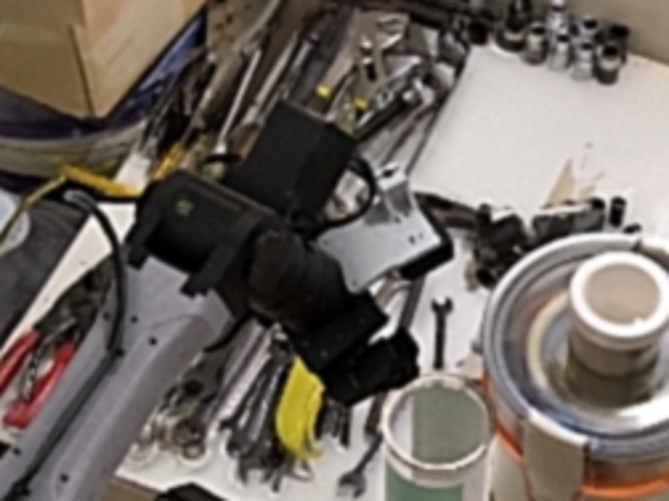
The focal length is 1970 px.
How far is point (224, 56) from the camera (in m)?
1.827
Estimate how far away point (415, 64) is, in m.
1.883
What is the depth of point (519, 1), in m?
1.875
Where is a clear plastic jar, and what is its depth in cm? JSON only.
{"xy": [447, 491], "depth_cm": 144.4}
